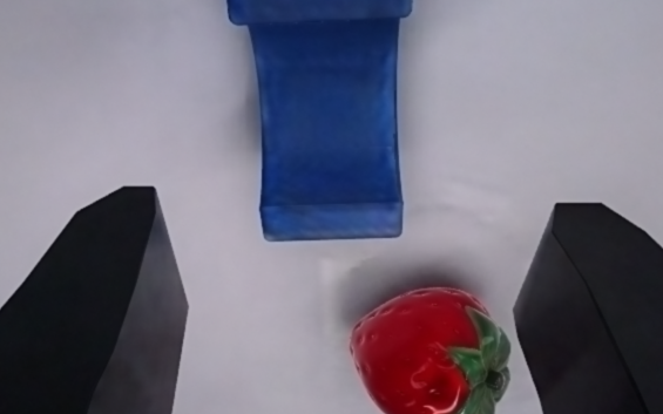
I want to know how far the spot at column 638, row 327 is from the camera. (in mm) I'd say 66mm.
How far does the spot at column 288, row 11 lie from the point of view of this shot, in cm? I'd say 9.7cm.
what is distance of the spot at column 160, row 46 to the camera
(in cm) 13.3cm, roughly.
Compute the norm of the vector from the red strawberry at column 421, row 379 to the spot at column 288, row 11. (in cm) Around 10.0cm.
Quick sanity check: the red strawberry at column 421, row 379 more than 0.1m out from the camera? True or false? true
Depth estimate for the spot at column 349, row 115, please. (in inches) Its depth is about 5.2in.
